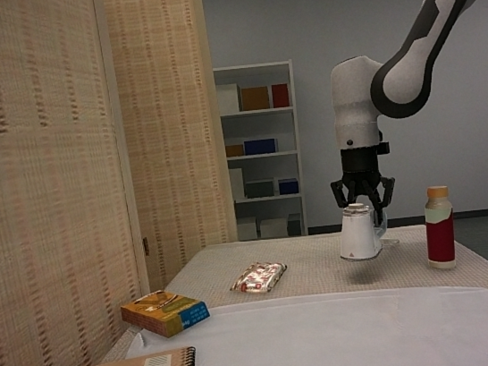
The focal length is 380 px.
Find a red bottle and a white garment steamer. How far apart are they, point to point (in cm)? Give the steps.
Red bottle: at (441, 218), depth ≈ 76.6 cm
White garment steamer: at (355, 245), depth ≈ 73.3 cm
Difference across the image ≈ 18.7 cm
Depth difference = 76.6 − 73.3 = 3.3 cm
Straight-line distance = √(difference across the image² + depth difference²) = √(18.7² + 3.3²) = 19.0 cm
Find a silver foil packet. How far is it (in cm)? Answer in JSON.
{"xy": [270, 272], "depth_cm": 83.0}
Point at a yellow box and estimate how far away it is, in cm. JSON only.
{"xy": [153, 310], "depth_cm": 65.5}
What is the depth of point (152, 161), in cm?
116.5
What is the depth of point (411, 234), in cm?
107.1
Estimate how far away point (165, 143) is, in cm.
116.5
